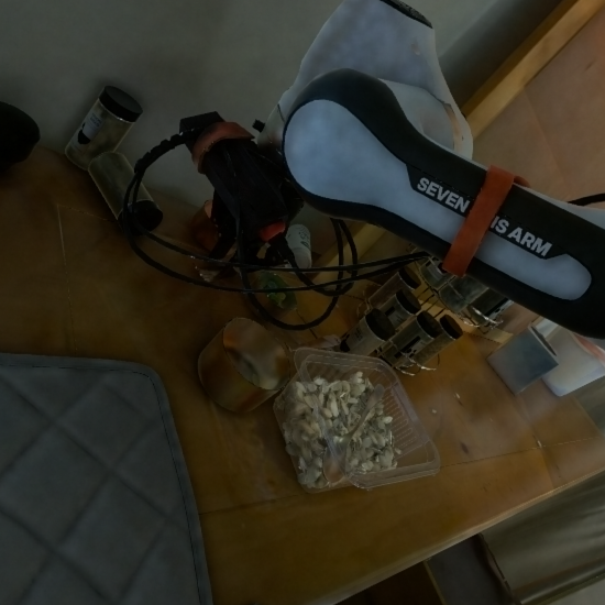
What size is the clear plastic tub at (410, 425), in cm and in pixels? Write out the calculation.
Physical span: about 14.2 cm
Edge pixels: (326, 350), (375, 486)
Span in pixels = sqrt((375 - 326)^2 + (486 - 350)^2) = 145 px
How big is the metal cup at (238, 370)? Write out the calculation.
Physical span: about 9.1 cm
Edge pixels: (212, 398), (273, 336)
Span in pixels = sqrt((273 - 212)^2 + (398 - 336)^2) = 87 px
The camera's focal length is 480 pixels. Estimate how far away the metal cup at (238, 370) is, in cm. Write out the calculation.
Depth = focal length * physical span / span in pixels = 480 * 9.1 / 87 = 50.2 cm
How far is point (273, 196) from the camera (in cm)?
41.7
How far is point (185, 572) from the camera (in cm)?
30.9
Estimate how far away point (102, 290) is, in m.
0.436
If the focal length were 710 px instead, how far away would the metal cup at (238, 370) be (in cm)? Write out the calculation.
Depth = focal length * physical span / span in pixels = 710 * 9.1 / 87 = 74.3 cm
